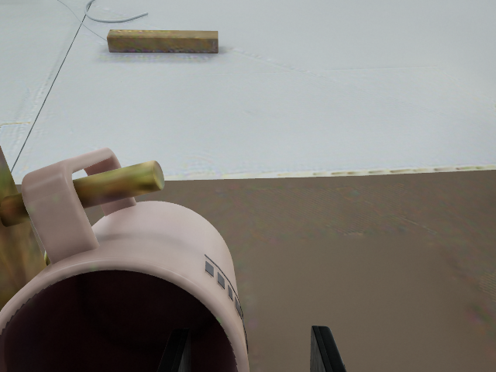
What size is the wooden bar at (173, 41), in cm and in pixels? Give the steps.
Physical size ≈ 17.6 cm
Edge pixels: (107, 40), (218, 42)
Size in pixels = √((218 − 107)² + (42 − 40)²) = 111 px
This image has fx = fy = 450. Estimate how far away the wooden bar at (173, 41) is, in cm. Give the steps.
Distance from the camera = focal length × physical size ÷ size in pixels = 450 × 17.6 ÷ 111 = 71.4 cm
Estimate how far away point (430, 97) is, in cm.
66.1
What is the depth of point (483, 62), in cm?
75.3
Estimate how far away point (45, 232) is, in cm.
13.7
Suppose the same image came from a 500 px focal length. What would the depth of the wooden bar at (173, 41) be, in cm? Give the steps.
Distance from the camera = focal length × physical size ÷ size in pixels = 500 × 17.6 ÷ 111 = 79.3 cm
